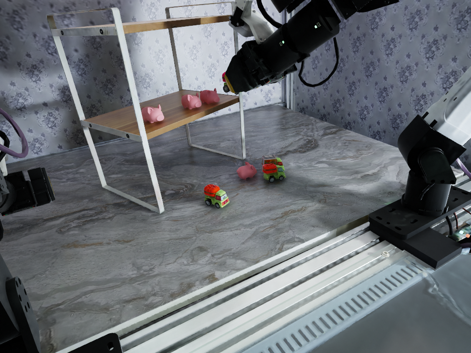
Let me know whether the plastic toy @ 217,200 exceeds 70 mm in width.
no
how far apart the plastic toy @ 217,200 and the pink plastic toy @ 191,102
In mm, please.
216
